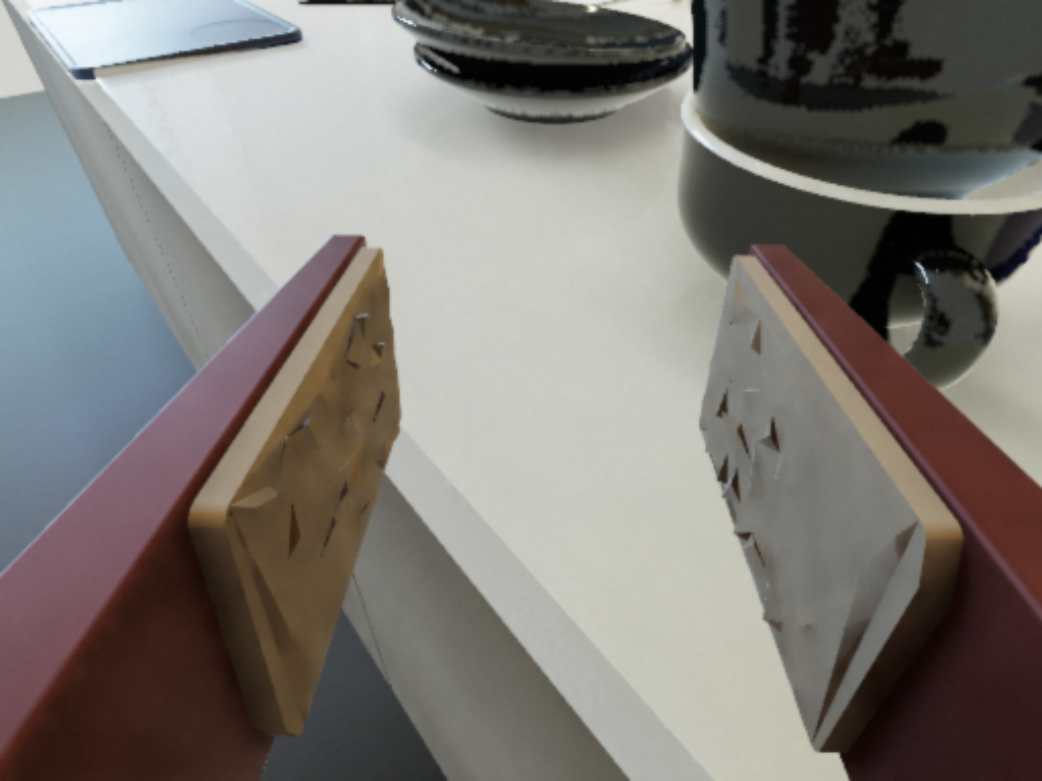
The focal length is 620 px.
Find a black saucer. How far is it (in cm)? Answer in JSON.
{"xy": [618, 43], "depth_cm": 35.4}
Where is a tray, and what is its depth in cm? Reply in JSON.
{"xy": [125, 43], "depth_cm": 42.2}
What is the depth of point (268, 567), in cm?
3.7
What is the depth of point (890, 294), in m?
0.16
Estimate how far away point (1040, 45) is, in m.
0.12
